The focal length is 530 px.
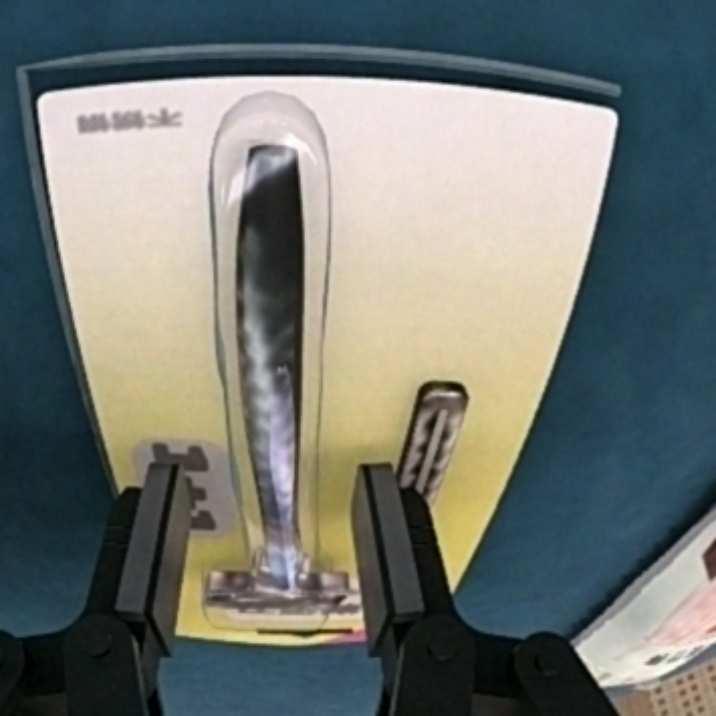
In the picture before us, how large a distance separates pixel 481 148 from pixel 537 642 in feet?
0.267

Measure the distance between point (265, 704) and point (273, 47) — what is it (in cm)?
30.0

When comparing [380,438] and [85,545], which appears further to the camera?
[85,545]

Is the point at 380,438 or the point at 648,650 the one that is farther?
the point at 648,650

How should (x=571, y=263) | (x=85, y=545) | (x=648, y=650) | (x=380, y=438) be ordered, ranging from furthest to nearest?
(x=648, y=650) > (x=85, y=545) > (x=380, y=438) > (x=571, y=263)

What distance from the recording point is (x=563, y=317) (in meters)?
0.100

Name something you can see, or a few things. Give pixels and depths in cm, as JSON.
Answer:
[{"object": "razor blister pack", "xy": [345, 204], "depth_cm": 8.1}]

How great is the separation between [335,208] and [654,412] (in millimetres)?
106

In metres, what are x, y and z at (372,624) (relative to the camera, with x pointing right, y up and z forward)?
(0.004, -0.051, 0.094)

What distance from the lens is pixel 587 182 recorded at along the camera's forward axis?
0.273ft

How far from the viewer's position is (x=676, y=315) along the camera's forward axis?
111mm

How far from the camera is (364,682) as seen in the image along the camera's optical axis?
0.231m

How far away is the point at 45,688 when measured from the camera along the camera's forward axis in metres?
0.064

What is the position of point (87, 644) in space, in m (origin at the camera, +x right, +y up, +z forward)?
(-0.041, -0.046, 0.067)

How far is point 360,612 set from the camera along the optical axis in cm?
16.6

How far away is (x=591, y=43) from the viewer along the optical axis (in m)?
0.073

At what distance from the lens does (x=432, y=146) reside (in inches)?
3.02
